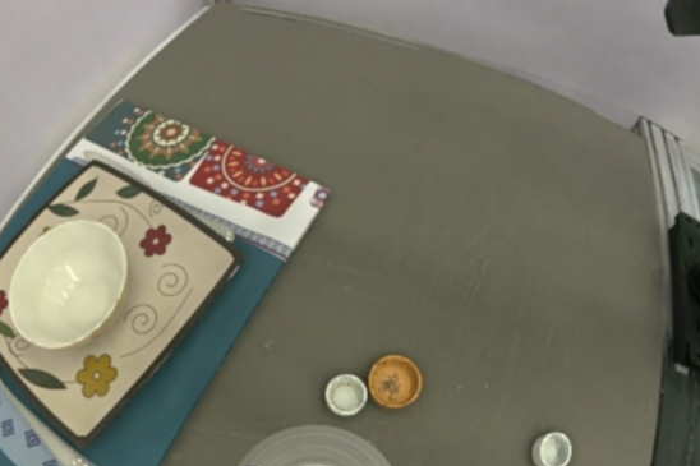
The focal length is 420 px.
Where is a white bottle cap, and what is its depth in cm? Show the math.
Position in the image: (350, 398)
Edge pixels: (326, 395), (366, 395)
Span in pixels = 366 - 326 = 40 px
Actual span: about 3.1 cm
Distance from the camera = focal length * actual span / span in pixels = 420 * 3.1 / 40 = 32.5 cm
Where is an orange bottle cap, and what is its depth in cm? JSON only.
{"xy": [392, 390], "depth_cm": 31.9}
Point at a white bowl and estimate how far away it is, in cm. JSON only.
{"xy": [87, 284], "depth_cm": 33.6}
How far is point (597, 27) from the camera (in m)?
0.43
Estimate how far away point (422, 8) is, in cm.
53.5
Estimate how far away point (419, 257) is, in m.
0.38
